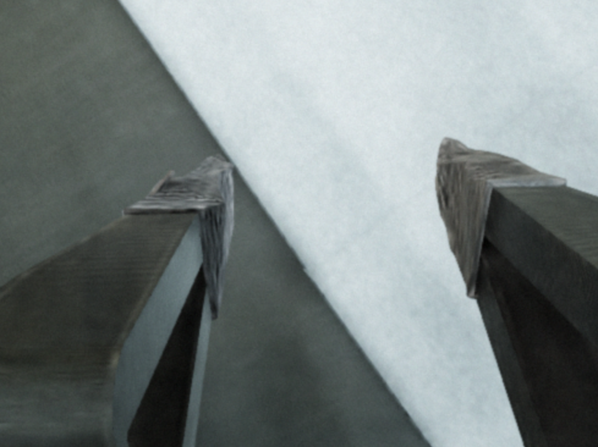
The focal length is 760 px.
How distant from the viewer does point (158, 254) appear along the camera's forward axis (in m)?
0.10

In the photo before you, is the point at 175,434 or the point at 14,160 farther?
the point at 14,160

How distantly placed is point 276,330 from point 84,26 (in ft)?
0.43

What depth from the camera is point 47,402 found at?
73 millimetres

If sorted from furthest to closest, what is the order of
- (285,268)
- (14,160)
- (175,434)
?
(14,160) > (285,268) > (175,434)

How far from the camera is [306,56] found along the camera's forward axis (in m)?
0.25

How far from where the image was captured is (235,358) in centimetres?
25.9

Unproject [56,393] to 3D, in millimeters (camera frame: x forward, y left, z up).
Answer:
(73, 23, -17)

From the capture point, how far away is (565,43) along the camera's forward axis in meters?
0.23

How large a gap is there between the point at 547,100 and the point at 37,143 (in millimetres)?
178

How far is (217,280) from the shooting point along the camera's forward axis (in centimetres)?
12.9

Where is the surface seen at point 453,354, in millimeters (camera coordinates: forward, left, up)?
(236, -48, -41)

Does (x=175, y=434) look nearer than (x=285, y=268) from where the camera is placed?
Yes

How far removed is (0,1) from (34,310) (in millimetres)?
237

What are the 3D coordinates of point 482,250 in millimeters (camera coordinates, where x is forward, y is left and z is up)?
(128, -31, -5)

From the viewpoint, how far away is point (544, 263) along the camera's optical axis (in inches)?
3.97

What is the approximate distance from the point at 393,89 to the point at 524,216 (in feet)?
0.47

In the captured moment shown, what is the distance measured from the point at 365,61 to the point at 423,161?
0.123ft

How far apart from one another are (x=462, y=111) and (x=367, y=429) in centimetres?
10.6

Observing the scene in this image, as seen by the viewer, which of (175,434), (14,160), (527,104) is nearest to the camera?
(175,434)

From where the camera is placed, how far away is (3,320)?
0.08m

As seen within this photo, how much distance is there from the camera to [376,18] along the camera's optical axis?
246 mm
